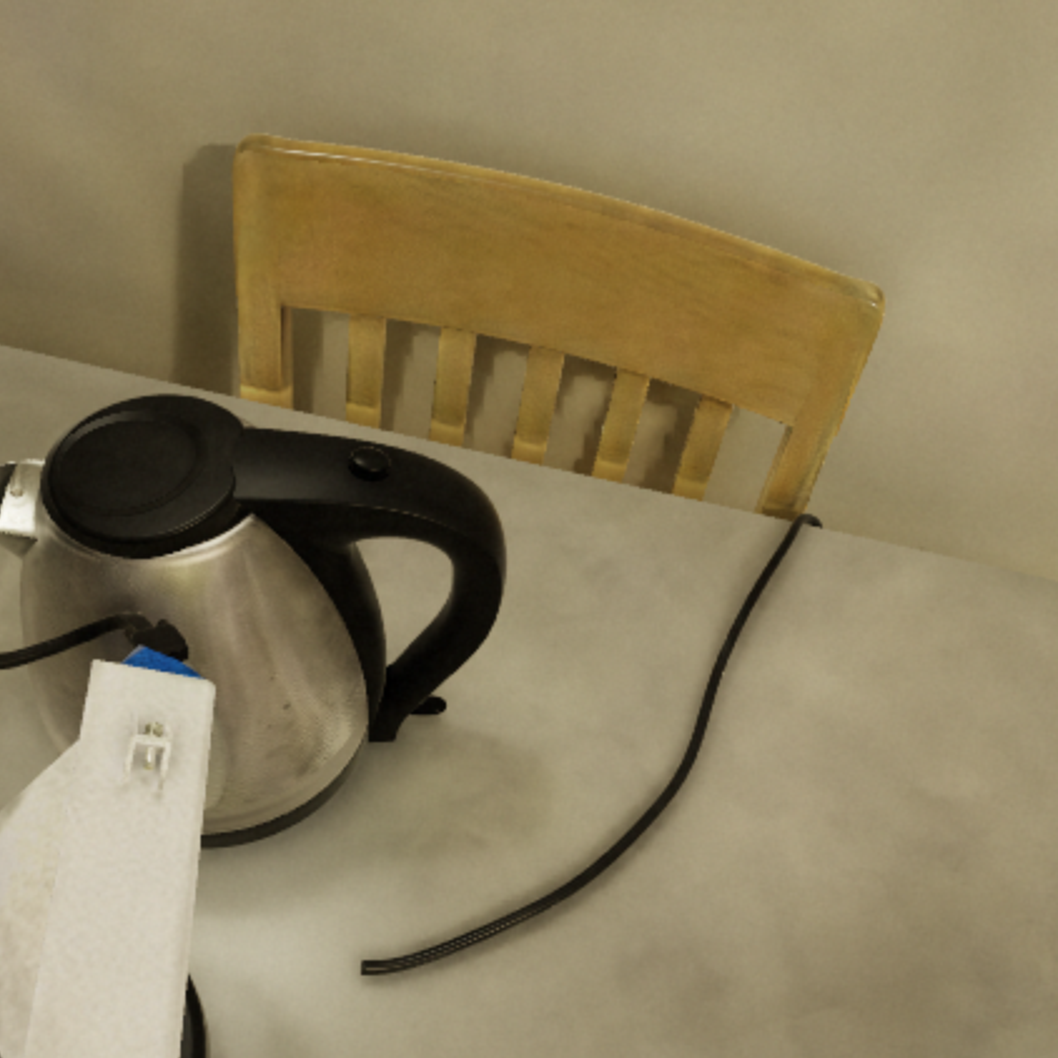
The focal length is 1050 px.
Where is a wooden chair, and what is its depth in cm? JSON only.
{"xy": [397, 267], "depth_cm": 69.4}
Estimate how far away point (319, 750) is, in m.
0.504
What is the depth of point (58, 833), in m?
0.292
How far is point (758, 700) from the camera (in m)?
0.638
